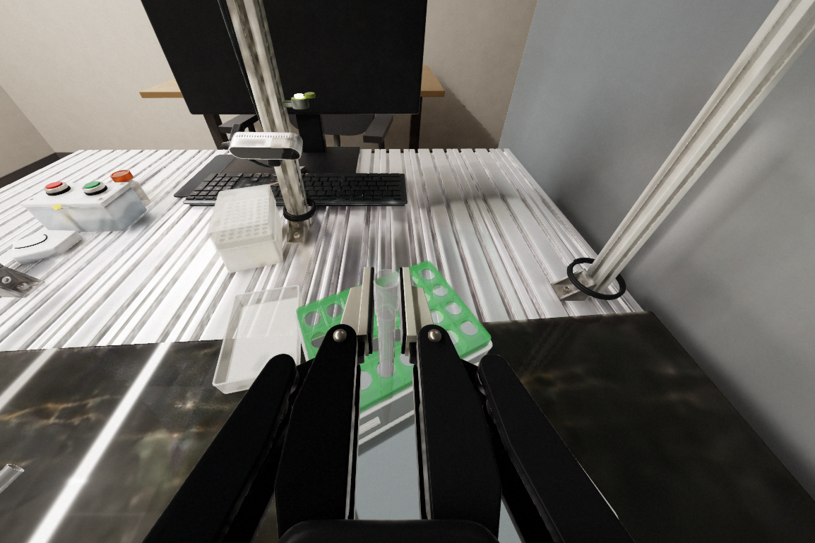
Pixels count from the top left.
Compared with the fingertips, the white pipette tip box at (245, 227) sits off to the side by 19.3 centimeters to the left.
The straight-line distance between the gripper tips and the keyboard at (351, 191) is 44.0 centimeters.
The camera's distance to the white pipette tip box at (245, 227) comes out to 37.8 centimeters.
